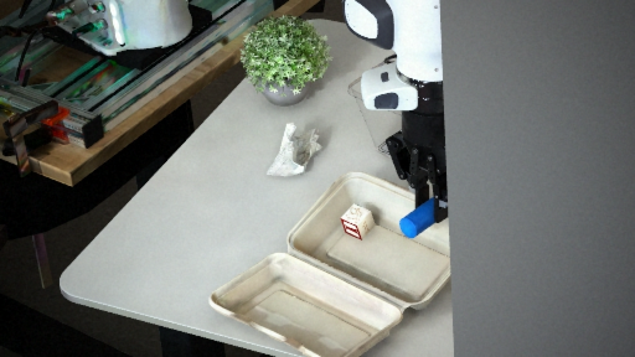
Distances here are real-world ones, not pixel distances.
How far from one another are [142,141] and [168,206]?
29.0 centimetres

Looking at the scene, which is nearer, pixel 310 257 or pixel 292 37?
pixel 310 257

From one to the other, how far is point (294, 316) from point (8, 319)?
1.234 meters

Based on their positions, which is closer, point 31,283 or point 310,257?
point 310,257

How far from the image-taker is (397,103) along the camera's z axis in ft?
9.041

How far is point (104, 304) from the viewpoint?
9.591ft

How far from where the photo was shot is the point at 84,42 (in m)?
3.394

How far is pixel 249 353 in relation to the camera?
13.055 feet

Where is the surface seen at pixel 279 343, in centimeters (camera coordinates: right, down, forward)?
(-4.8, 21.0, 283.0)

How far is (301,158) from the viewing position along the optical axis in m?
3.159

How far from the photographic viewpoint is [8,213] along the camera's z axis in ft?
10.626

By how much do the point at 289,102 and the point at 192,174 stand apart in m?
0.209

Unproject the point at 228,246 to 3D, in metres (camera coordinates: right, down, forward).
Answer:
(-0.120, 0.091, 3.011)

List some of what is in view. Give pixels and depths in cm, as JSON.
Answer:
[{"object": "blue block", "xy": [423, 218], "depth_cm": 286.3}, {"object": "small white block", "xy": [365, 222], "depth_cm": 296.0}, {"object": "green potted plant", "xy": [285, 77], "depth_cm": 326.4}, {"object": "crumpled tissue", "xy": [294, 155], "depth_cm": 313.5}]

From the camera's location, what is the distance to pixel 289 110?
10.756 ft

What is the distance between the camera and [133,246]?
302.6 centimetres

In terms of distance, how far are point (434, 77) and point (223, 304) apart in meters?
0.415

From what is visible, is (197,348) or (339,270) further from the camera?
(197,348)
